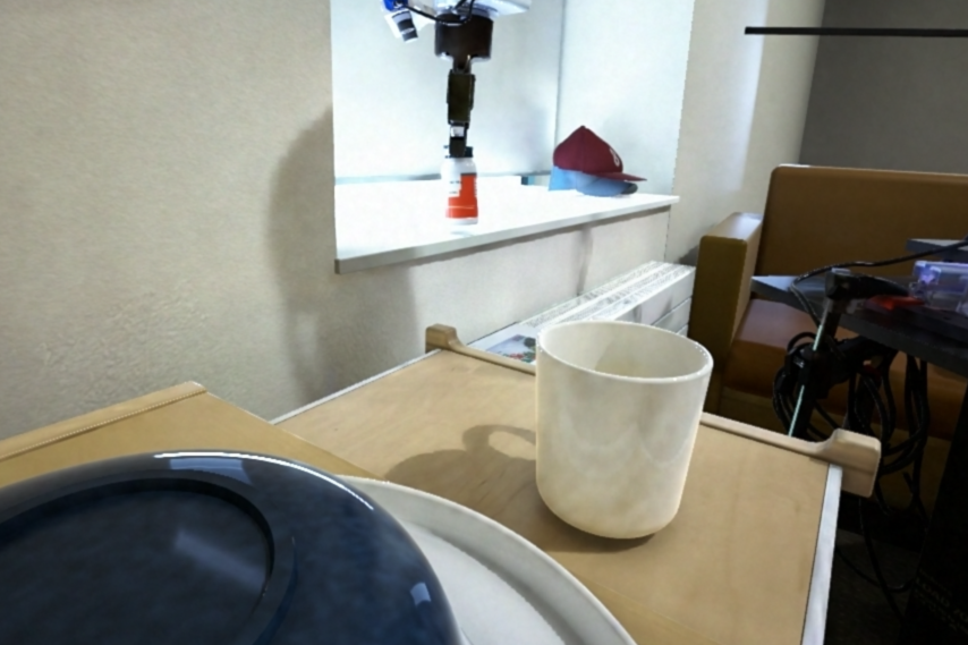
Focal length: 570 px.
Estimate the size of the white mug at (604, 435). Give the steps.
Physical span ≈ 12.3 cm
Edge pixels: (582, 530), (631, 323)
Span in the image = √((631 − 582)² + (530 − 323)²) = 213 px
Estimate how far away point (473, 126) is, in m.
1.397
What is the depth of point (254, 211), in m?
0.508
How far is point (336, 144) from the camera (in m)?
1.047
